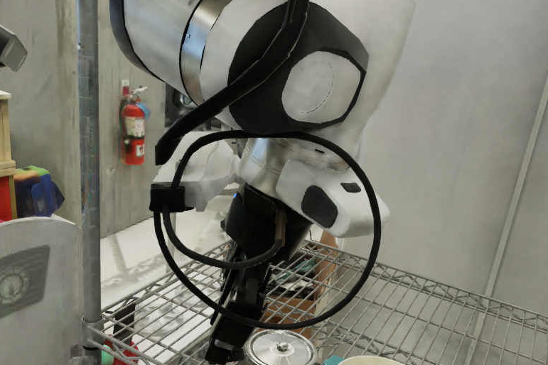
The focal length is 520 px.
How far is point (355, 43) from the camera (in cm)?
32.7
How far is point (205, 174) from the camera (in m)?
0.383
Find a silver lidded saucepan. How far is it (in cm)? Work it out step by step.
Location: (264, 344)
Edges: (246, 349), (316, 352)
Span in pixels = √((316 - 246)² + (352 - 349)²) = 70 px
Real span ≈ 9.8 cm
Distance from the camera = focal length × real span / span in pixels = 520 × 9.8 / 70 = 72.8 cm
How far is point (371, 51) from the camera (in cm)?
35.3
